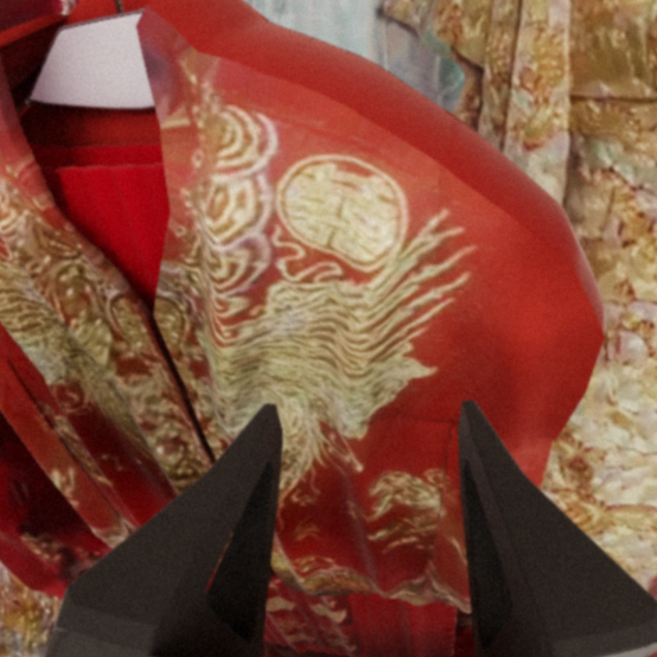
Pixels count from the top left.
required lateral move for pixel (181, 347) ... Left.
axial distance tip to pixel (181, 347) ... 0.088 m.
